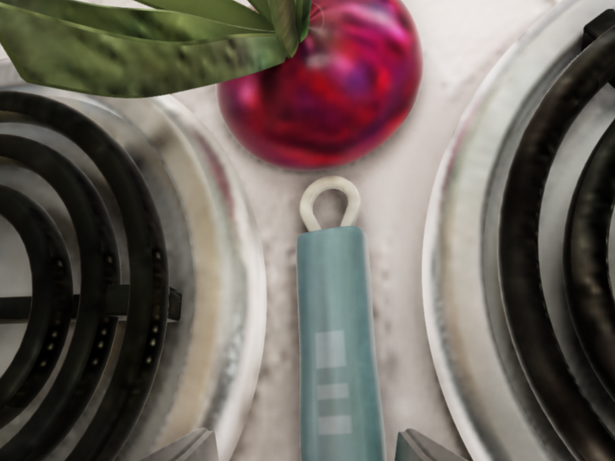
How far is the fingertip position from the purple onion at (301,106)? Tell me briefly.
It measures 6.5 cm.
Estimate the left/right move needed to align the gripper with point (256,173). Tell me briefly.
1.2 cm to the left, roughly.
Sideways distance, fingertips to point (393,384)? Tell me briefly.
Around 1.7 cm to the right.
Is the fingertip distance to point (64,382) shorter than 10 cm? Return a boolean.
true
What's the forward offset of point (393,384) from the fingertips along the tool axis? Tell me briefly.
Close to 1.8 cm.
